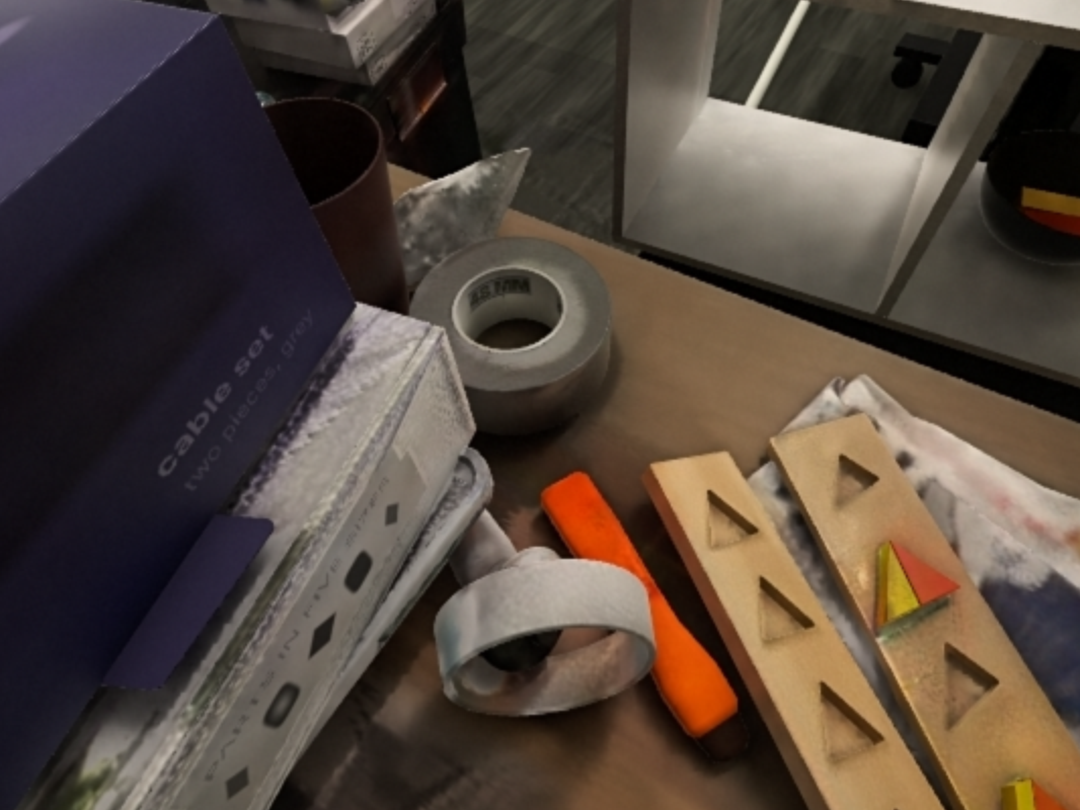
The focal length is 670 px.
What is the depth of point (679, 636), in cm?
29.7
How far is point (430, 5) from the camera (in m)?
1.088
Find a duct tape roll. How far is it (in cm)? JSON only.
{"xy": [542, 389], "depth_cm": 34.4}
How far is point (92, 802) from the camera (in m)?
0.181
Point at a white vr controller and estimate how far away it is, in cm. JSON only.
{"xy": [509, 628], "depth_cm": 23.4}
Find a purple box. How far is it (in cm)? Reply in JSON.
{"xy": [53, 302], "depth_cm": 13.9}
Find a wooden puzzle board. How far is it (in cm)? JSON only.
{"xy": [983, 707], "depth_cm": 27.9}
